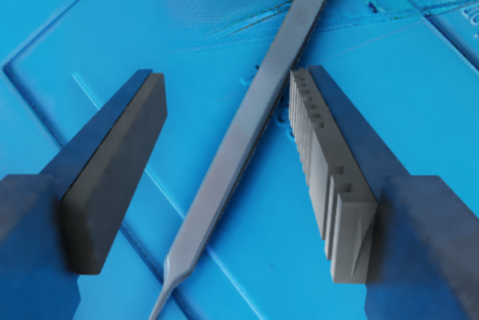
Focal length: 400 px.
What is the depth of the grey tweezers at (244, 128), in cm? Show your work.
True size: about 1.0 cm
Edges: (231, 122), (262, 137)
Size in pixels = sqrt((262 - 231)^2 + (137 - 122)^2) = 34 px
Depth = focal length * true size / size in pixels = 400 * 1.0 / 34 = 11.8 cm
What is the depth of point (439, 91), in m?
0.12
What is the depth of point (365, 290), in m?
0.12
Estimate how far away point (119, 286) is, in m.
0.13
